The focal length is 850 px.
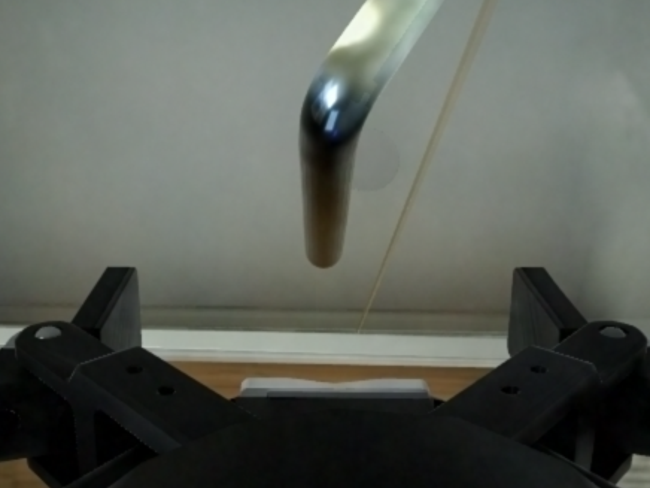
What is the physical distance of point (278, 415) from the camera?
0.420 ft

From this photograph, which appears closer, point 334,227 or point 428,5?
point 428,5

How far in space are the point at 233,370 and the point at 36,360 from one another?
46.91 inches

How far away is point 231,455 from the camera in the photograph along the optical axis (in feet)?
0.237

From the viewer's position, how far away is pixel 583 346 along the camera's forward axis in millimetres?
147

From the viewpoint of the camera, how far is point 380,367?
4.332 ft

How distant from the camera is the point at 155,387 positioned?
0.405ft

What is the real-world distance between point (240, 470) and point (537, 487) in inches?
1.01

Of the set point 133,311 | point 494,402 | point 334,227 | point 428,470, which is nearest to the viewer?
point 428,470

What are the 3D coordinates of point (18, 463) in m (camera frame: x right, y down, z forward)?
(-0.467, 0.334, 1.281)

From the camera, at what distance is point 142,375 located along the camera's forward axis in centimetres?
12.7

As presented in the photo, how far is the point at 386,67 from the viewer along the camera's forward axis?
23.9cm

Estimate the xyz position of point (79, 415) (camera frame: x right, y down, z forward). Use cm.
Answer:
(-3.9, 2.7, 13.3)

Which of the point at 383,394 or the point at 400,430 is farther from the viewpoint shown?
the point at 383,394

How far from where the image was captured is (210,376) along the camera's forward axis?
4.311 ft

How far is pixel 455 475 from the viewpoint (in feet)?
0.224

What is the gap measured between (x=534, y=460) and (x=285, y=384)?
0.063 m

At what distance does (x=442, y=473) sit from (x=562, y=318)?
0.104 meters

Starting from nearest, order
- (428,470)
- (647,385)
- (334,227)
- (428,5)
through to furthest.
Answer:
(428,470) → (647,385) → (428,5) → (334,227)

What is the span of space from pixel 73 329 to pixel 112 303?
0.75 inches

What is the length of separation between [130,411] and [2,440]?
0.042 metres

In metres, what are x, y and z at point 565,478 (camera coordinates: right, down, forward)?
(0.022, 0.021, 0.077)

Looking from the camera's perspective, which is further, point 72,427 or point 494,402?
point 72,427
